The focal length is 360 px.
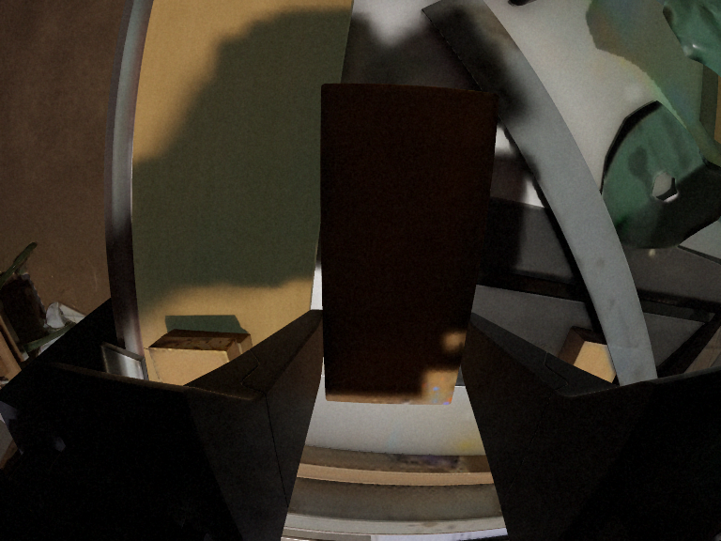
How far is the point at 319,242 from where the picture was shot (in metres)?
0.185

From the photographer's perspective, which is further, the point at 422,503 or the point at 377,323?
the point at 422,503

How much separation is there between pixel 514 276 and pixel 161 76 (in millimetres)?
245

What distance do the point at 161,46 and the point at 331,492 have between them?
0.280 metres

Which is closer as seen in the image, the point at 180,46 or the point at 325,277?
the point at 325,277

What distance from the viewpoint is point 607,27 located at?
0.144 meters

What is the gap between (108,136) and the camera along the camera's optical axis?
17.1 cm

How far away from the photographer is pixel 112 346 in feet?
0.669

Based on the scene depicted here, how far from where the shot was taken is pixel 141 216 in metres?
0.160

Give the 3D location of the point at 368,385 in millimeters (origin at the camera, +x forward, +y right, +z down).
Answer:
(106, 2, 35)

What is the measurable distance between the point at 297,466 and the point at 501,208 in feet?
0.521

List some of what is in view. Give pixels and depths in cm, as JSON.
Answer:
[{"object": "long wooden strip", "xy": [317, 462], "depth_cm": 22.0}, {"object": "flat metal strip", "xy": [504, 66], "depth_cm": 15.0}, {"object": "dark brown wood block", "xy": [387, 229], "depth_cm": 8.9}]

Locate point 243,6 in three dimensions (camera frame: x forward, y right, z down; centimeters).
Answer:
(12.9, -5.3, -12.0)

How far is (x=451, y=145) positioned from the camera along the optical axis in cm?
8.1

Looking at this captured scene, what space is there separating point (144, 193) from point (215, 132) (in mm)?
49

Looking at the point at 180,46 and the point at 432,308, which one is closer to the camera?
the point at 432,308

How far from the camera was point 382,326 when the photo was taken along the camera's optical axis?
0.322 ft

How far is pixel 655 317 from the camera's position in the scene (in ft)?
0.687
